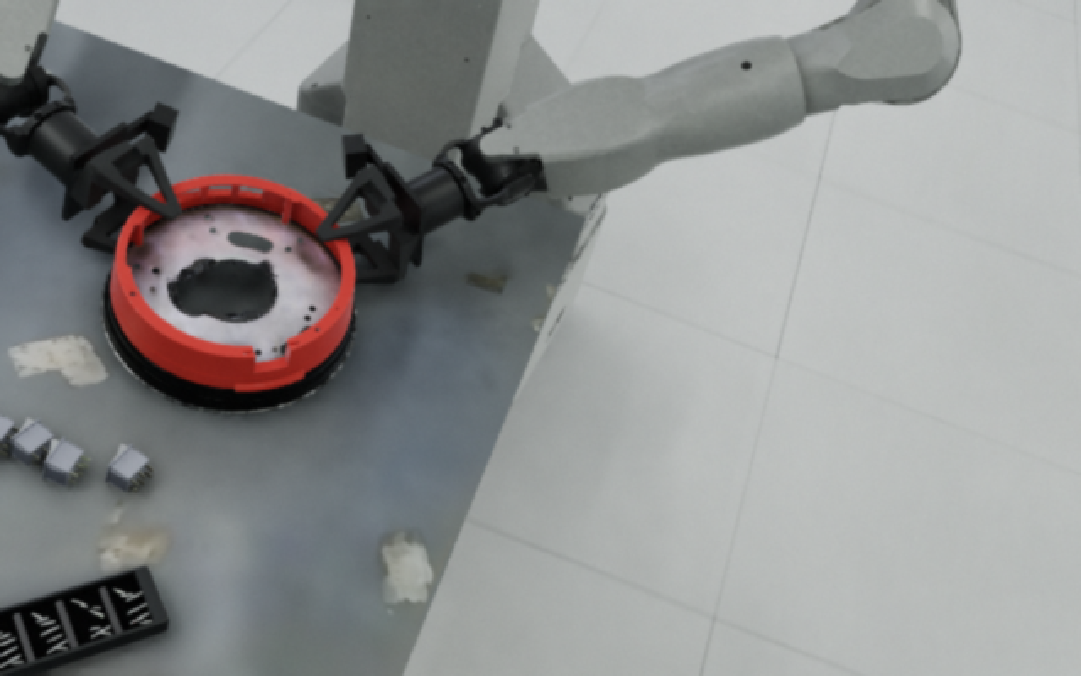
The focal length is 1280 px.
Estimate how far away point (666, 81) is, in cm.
129.8
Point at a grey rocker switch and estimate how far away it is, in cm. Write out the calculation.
Position in the image: (132, 472)
Opposite edges: (120, 488), (140, 452)
Span in the image = sqrt((140 - 120)**2 + (488 - 452)**2) = 41 px
True span ~ 3.4 cm
Distance = focal length * true span / span in the image = 1280 * 3.4 / 41 = 106.1 cm
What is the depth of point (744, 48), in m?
1.299
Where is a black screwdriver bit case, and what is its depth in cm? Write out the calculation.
Position in the image: (100, 612)
Opposite edges: (66, 588), (88, 657)
Span in the image = sqrt((88 - 66)**2 + (657 - 588)**2) = 72 px
True span ~ 5.8 cm
Distance = focal length * true span / span in the image = 1280 * 5.8 / 72 = 103.1 cm
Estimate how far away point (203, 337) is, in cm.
116.3
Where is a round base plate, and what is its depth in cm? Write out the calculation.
Position in the image: (184, 354)
Opposite edges: (101, 294), (353, 294)
Span in the image = 353 - 101 = 252 px
True span ~ 22.9 cm
Distance = focal length * true span / span in the image = 1280 * 22.9 / 252 = 116.3 cm
